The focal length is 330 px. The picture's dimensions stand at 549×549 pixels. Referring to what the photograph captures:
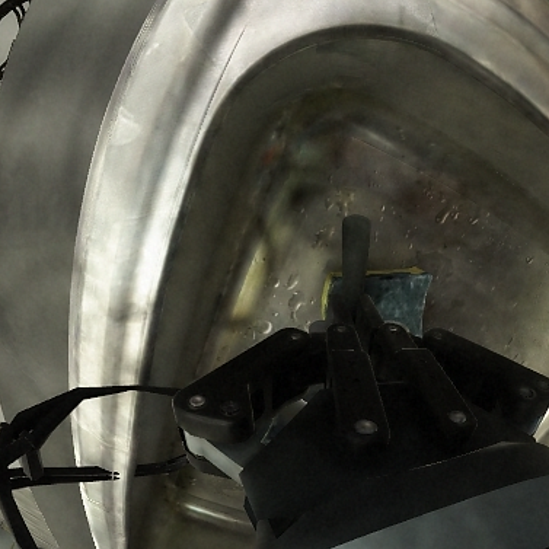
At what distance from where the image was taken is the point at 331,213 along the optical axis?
0.21 m

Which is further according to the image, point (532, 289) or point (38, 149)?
point (532, 289)

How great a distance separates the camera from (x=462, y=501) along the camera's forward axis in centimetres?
2.9

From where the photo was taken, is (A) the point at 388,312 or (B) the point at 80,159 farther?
(A) the point at 388,312

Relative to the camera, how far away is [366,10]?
2.49 inches

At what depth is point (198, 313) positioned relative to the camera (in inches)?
8.82

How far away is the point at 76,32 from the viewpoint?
0.230 feet

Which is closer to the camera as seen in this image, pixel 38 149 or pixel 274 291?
pixel 38 149

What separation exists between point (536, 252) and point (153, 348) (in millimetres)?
264

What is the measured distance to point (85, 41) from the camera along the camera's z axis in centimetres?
7.1

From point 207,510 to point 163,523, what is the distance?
6.0 centimetres

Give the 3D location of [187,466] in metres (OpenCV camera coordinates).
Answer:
(-0.098, 0.207, 0.304)

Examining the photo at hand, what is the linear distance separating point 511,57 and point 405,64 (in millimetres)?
36

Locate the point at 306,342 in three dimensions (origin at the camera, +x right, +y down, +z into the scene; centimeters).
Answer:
(1.2, 2.5, 11.6)

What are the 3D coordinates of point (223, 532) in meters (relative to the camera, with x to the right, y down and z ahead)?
(-0.071, 0.329, 0.323)

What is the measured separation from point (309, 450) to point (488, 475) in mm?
46

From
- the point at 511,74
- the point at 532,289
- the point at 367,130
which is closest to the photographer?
the point at 511,74

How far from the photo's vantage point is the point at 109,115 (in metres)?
0.08

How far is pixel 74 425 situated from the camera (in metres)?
0.12

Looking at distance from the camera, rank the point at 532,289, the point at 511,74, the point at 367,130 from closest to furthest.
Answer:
1. the point at 511,74
2. the point at 367,130
3. the point at 532,289

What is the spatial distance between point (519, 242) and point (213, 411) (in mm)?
238

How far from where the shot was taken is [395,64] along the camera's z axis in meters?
0.09

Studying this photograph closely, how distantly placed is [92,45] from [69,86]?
0.01 metres
